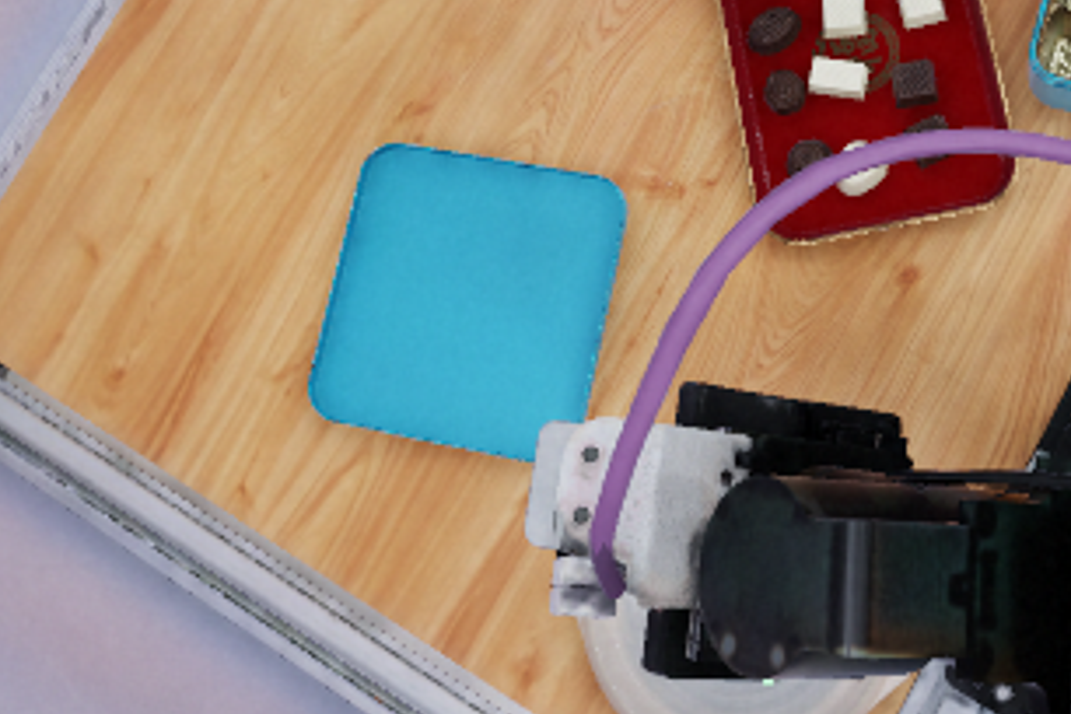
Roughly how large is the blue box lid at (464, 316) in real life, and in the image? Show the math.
True size ≈ 19.0 cm
Opposite edges: (437, 444), (498, 157)
Size in the image = √((498 - 437)² + (444 - 157)²) = 293 px
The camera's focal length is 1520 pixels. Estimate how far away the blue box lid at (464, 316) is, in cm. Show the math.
Distance from the camera = focal length × true size / size in the image = 1520 × 19.0 / 293 = 98.6 cm
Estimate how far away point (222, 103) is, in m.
1.059
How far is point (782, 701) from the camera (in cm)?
89.4
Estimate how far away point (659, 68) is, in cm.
100.8
